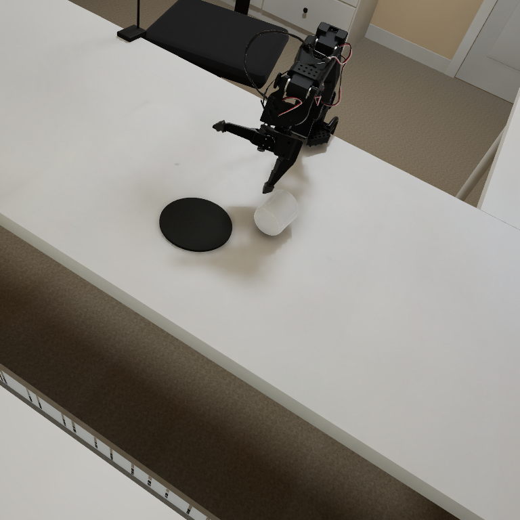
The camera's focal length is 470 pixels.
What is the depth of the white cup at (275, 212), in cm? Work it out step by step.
Real size ≈ 7.8 cm
Edges: (260, 228), (293, 196)
Size in pixels = √((293 - 260)² + (228 - 196)²) = 46 px
Distance = focal length × real size / size in pixels = 470 × 7.8 / 46 = 79.7 cm
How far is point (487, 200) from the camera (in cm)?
101.7
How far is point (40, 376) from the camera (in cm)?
131.6
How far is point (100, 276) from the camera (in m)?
0.69
